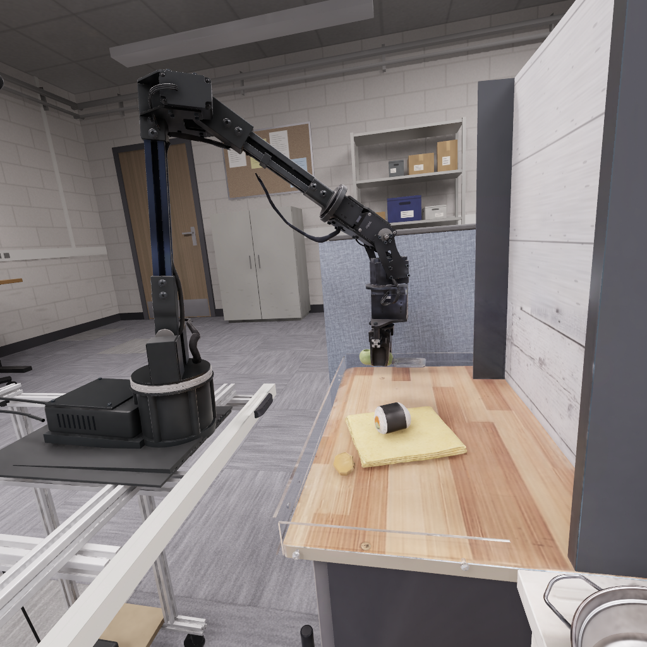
Depth of pixel (x=246, y=438) from the viewer?
The depth is 1618 mm.

What is the distance between the camera and the yellow cloth at (x=422, y=447)?
Close to 380 mm.

Would you say pixel (x=117, y=476) or pixel (x=193, y=581) is farther from the camera?
Pixel (x=193, y=581), it's more distant.

